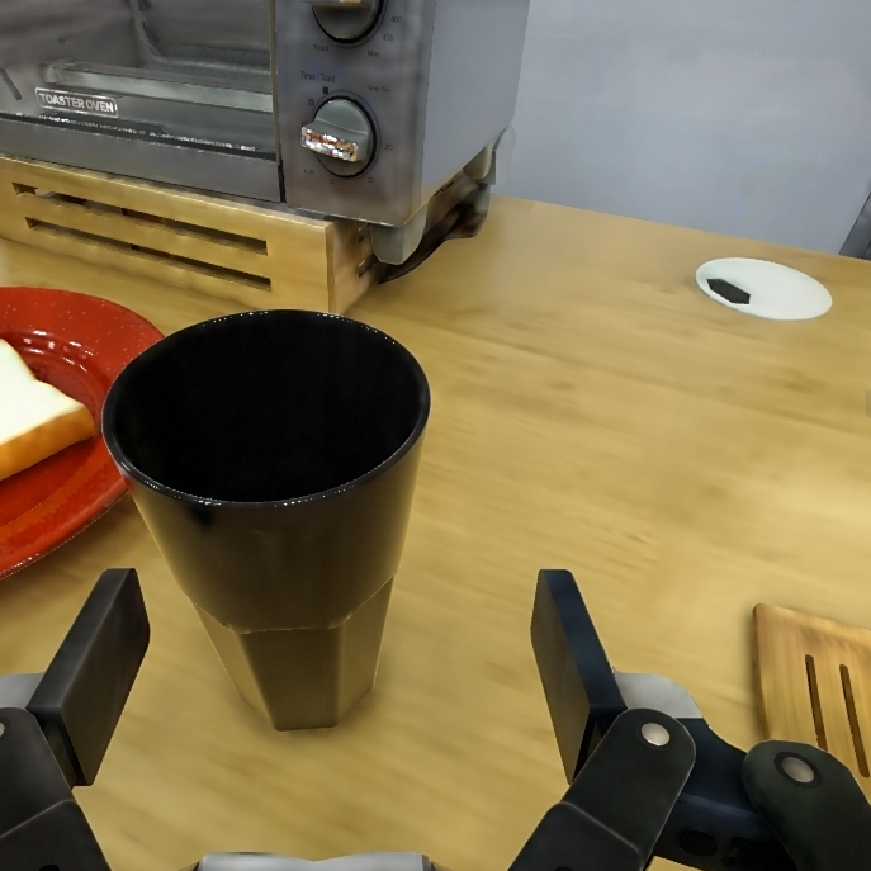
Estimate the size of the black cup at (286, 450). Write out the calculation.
True span: about 10.9 cm
Edge pixels: (218, 317), (382, 640)
Span in the image = sqrt((382 - 218)^2 + (640 - 317)^2) = 362 px
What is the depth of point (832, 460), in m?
0.332
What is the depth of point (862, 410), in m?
0.363
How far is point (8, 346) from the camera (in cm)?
35.2
